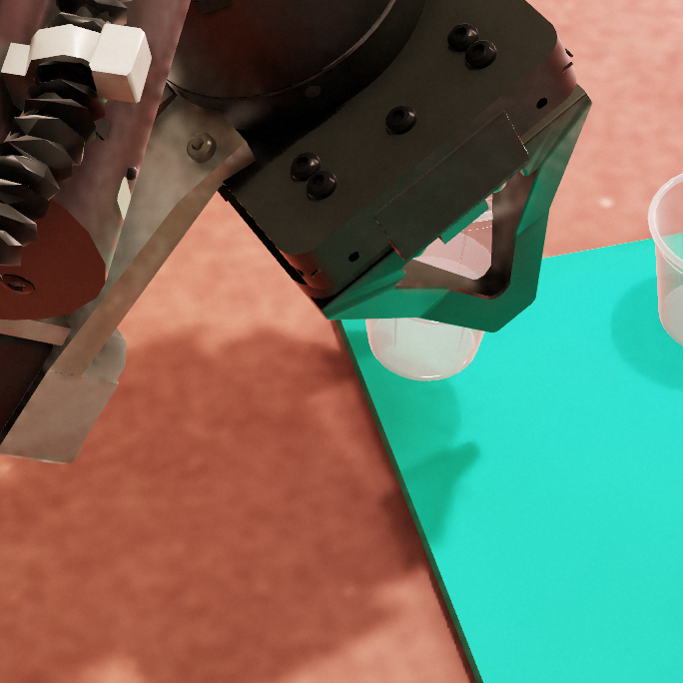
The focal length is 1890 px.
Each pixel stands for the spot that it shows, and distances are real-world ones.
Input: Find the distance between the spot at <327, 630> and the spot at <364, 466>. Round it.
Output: Roughly 5 cm in a straight line.
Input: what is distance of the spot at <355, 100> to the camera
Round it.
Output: I'd estimate 36 cm.
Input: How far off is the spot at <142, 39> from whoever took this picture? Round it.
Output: 23 cm, roughly.
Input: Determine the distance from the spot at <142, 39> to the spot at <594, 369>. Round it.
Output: My estimate is 27 cm.
